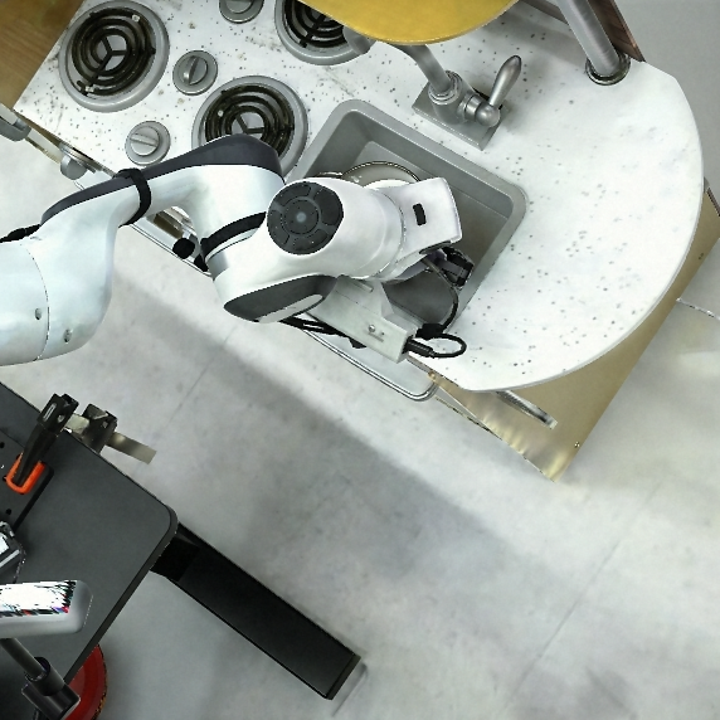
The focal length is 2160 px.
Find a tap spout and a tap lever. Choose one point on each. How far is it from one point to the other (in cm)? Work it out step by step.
Tap spout: pixel (418, 50), depth: about 213.7 cm
Tap lever: pixel (487, 116), depth: about 222.0 cm
Gap in the image plane: about 9.6 cm
Depth gap = 222.0 - 213.7 = 8.3 cm
Distance = sqrt(gap in the image plane^2 + depth gap^2) = sqrt(9.6^2 + 8.3^2) = 12.7 cm
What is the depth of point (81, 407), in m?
3.012
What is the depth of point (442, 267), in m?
2.169
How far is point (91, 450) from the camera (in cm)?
219.3
